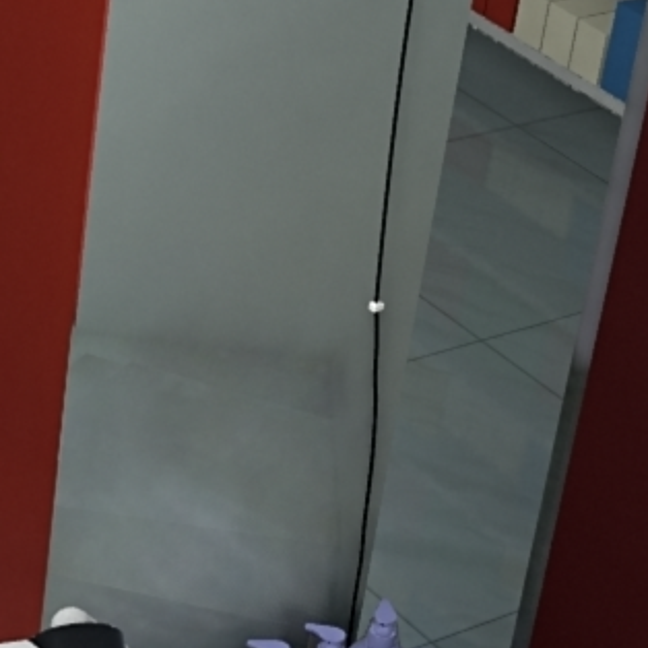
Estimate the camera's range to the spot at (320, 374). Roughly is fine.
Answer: Depth: 3.2 m.
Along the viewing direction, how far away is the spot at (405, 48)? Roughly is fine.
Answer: The spot at (405, 48) sits about 3.0 m away.
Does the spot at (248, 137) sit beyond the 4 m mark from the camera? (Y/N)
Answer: N
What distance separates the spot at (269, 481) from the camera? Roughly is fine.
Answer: It's roughly 3.2 m from the lens.
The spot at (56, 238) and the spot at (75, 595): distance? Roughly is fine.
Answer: Straight line: 0.5 m.
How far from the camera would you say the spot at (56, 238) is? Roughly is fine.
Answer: It's roughly 2.9 m from the lens.
